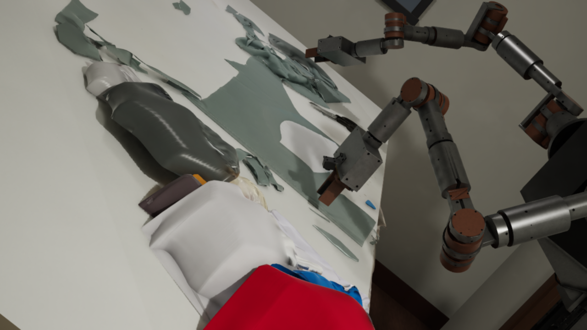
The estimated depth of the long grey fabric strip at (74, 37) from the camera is 1.85 m.
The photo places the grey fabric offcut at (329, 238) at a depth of 1.95 m.
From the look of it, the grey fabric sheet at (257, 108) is 2.37 m from the camera.
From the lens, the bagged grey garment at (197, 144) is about 1.59 m away.
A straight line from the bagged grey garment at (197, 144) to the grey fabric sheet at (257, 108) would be 0.78 m long.
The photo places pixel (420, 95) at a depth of 1.92 m.
